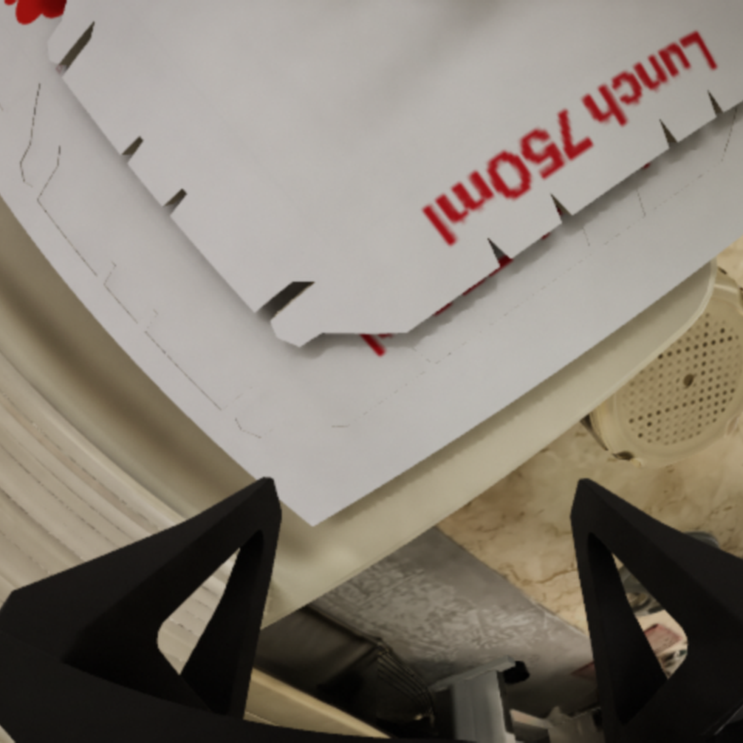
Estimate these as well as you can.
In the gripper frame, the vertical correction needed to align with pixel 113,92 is 12 centimeters up.
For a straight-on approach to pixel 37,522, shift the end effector 21 centimeters left and 7 centimeters down.
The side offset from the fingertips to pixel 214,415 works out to 10 centimeters left.
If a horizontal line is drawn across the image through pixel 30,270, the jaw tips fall below it.
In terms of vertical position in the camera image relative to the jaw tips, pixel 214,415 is further up.
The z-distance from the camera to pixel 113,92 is 12 centimeters.
